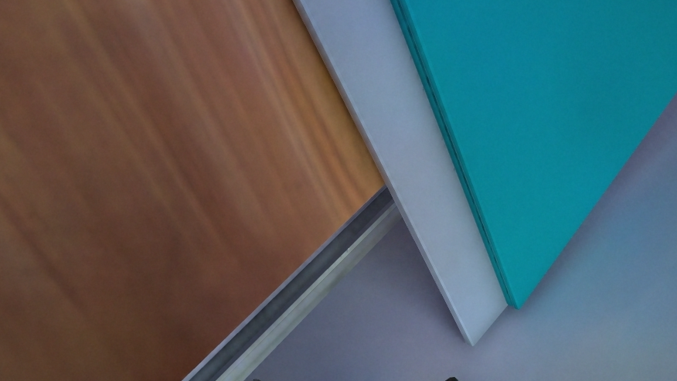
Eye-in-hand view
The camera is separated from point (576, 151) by 19.3 centimetres.
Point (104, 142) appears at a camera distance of 10.1 centimetres.
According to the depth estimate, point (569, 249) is 21.5 centimetres from the camera.
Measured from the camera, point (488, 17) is 14.2 centimetres away.
